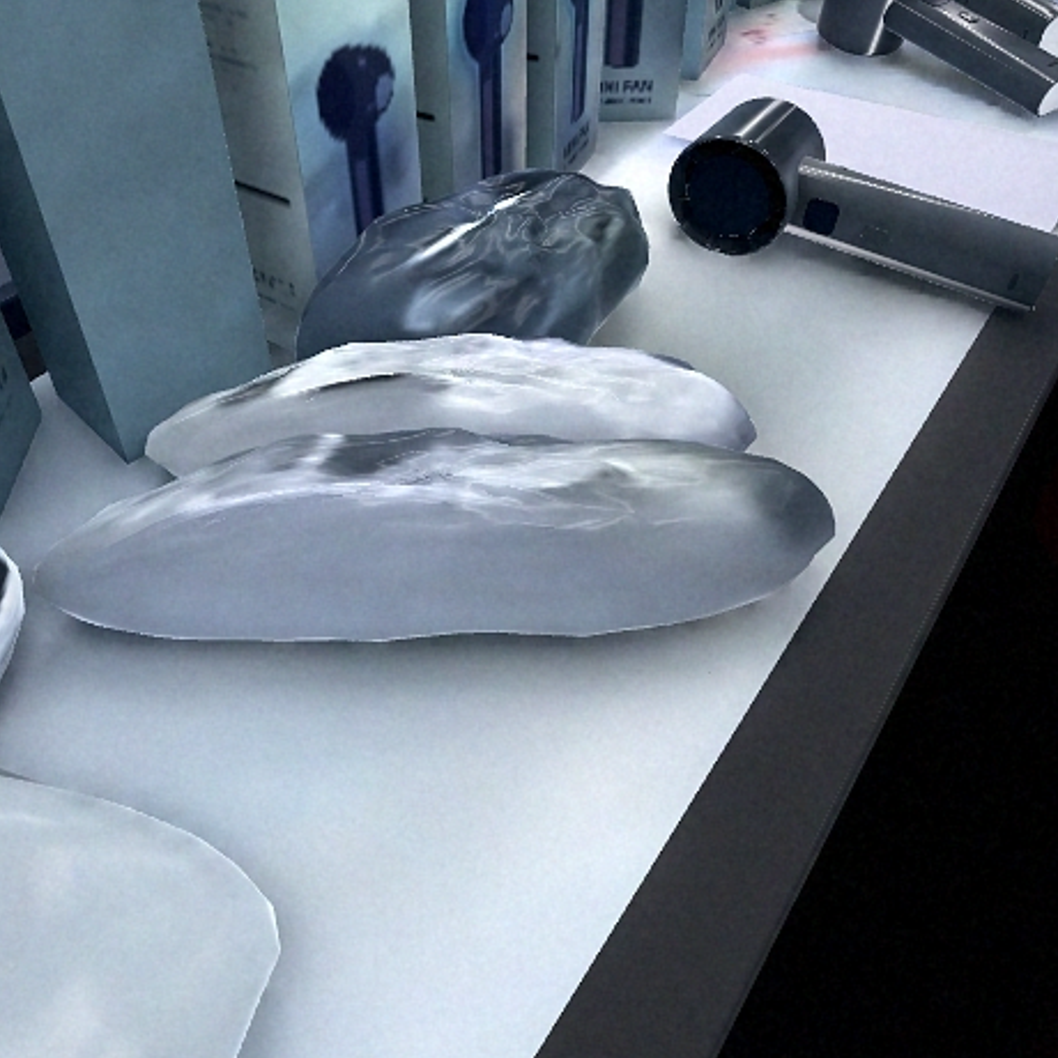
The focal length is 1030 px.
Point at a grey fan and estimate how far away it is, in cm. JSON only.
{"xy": [884, 221], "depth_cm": 45.7}
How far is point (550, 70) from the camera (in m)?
0.490
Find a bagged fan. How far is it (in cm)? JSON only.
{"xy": [348, 571], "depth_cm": 29.4}
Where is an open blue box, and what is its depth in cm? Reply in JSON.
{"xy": [102, 205], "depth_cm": 33.7}
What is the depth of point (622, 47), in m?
0.580
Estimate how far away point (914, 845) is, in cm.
104.7
